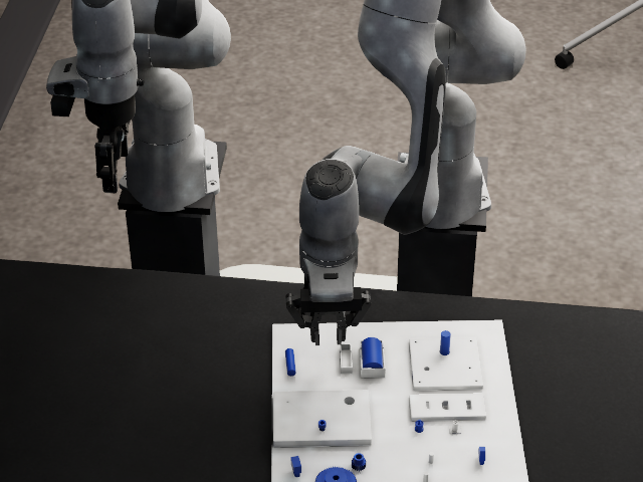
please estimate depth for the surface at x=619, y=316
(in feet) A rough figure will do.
about 8 ft

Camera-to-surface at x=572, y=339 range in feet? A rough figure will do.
about 8 ft

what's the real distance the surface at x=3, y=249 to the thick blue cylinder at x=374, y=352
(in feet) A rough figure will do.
about 6 ft

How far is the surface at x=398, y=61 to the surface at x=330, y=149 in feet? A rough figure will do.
about 7 ft

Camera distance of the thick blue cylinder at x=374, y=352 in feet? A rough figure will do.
about 8 ft

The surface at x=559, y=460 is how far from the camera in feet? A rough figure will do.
about 7 ft

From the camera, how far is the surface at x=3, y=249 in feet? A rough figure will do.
about 13 ft

